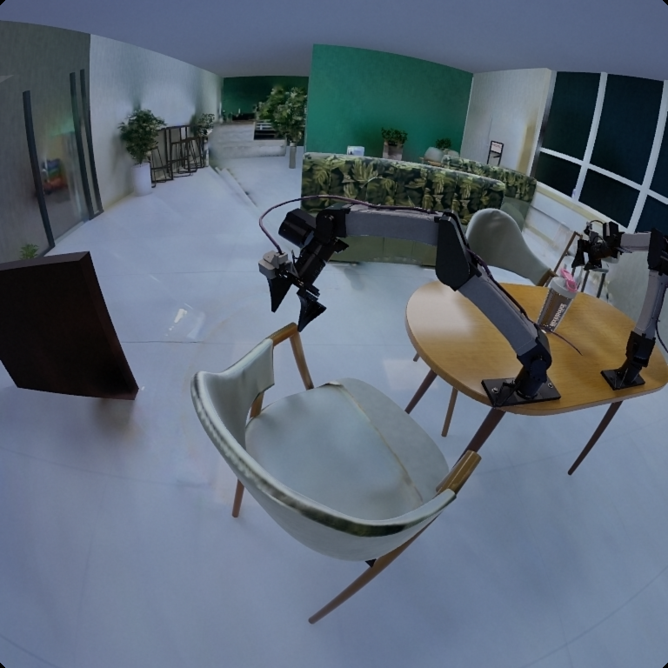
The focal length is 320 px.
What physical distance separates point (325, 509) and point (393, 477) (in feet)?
1.319

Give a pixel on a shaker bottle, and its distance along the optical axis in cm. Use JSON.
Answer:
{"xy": [557, 301], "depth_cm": 77.9}

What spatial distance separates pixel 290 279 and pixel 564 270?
796mm

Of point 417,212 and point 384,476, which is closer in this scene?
point 417,212

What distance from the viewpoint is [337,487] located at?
2.103ft

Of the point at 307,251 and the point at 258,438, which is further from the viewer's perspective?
the point at 258,438

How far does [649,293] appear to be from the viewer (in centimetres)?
61.0

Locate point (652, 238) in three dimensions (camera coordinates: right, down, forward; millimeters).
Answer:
(921, -275, 577)

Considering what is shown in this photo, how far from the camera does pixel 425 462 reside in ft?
2.303

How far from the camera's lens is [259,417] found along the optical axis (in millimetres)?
766

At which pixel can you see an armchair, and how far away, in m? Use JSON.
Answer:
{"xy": [323, 439], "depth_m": 0.734}

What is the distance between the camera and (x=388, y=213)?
55.9 cm

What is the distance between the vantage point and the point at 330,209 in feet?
1.923

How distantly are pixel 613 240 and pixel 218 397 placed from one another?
4.116ft

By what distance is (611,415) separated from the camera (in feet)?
3.058

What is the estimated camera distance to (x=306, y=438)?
28.77 inches

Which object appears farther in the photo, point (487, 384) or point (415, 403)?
point (415, 403)

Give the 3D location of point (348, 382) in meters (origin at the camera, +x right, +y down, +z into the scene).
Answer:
(0.040, 0.135, 0.898)

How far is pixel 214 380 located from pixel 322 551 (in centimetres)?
31.6
